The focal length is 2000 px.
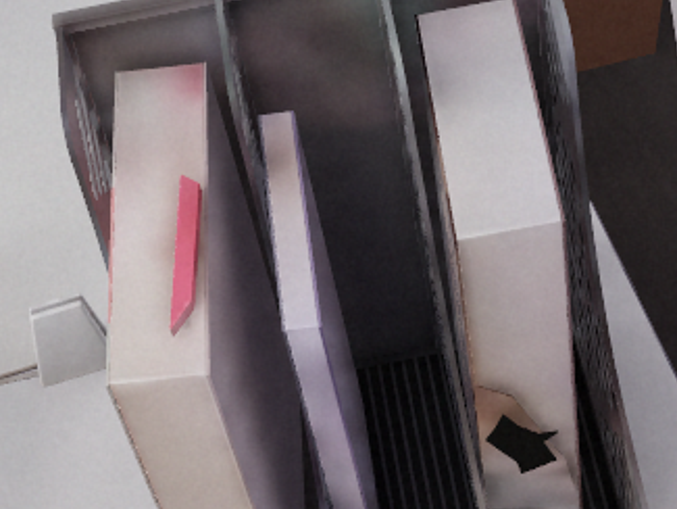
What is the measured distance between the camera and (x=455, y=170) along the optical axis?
87.3 centimetres

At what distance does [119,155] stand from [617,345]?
36.0cm

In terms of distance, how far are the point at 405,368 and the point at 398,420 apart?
36 mm

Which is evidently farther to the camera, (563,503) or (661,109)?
(661,109)

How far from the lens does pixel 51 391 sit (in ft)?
3.87

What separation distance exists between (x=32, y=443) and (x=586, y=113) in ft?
3.91

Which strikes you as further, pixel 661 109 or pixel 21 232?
pixel 661 109

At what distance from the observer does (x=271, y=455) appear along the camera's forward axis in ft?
3.24

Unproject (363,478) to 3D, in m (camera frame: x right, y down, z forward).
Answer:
(0.012, 0.110, 0.987)

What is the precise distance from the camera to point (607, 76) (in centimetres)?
225.8

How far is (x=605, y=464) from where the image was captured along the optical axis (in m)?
1.09

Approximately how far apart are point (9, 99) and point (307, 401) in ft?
1.67

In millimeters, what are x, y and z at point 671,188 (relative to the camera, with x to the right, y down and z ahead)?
(355, -70, 2141)

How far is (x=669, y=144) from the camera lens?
85.84 inches

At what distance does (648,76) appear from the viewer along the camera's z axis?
7.378 ft

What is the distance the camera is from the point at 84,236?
125.1 cm

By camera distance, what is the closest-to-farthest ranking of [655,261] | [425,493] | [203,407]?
[203,407] → [425,493] → [655,261]
